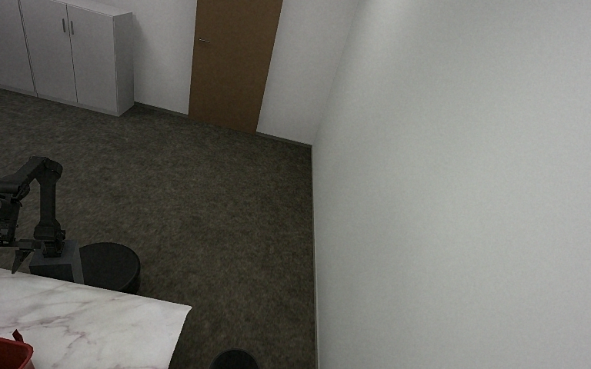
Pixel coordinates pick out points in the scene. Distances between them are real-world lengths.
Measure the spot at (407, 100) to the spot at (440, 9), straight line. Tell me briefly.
I'd say 0.40 meters.
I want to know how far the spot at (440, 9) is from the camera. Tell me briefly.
That's 1.42 meters.
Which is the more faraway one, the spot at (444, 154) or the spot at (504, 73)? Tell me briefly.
The spot at (444, 154), it's more distant.
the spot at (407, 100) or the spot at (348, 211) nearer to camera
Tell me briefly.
The spot at (407, 100) is closer to the camera.
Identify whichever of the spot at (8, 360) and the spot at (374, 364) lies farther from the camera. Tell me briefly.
The spot at (374, 364) is the farther one.
